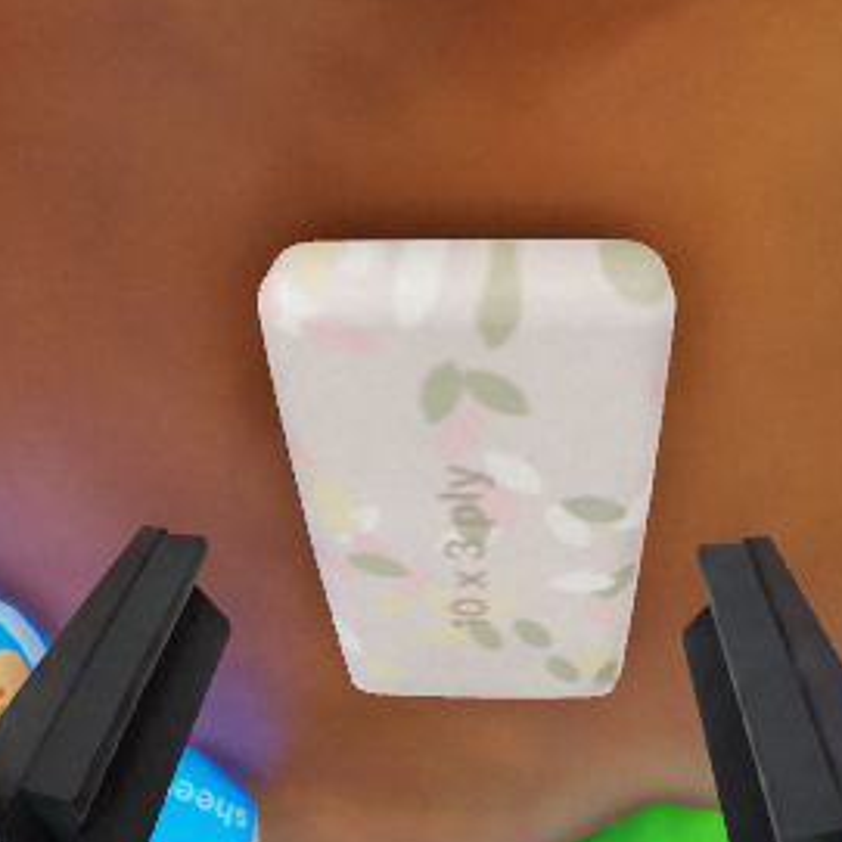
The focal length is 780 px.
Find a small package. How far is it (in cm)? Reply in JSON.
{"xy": [539, 411], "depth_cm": 11.3}
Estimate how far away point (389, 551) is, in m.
0.130
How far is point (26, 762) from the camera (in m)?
0.069
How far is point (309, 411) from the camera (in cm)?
11.4
